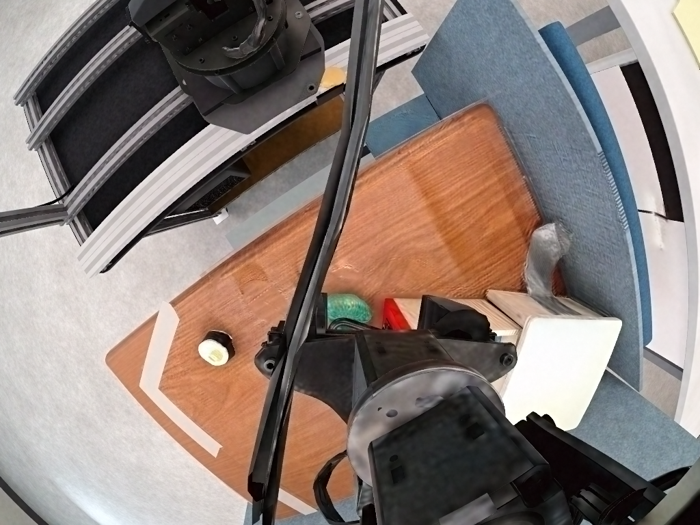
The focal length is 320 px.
the surface at (52,72) distance to camera ... 26.1 cm.
farther from lens, the surface at (521,148) or the drawer cabinet at pixel (577,347) ... The surface at (521,148).
Euclidean distance the drawer cabinet at pixel (577,347) to the surface at (52,72) ... 77.4 cm.
straight-line distance the surface at (521,148) to the surface at (377,284) ... 22.6 cm.
the surface at (177,258) z-depth ... 95.3 cm.
the surface at (453,260) observed depth ... 33.1 cm.
additional distance the surface at (450,56) beyond the surface at (303,383) ... 20.0 cm.
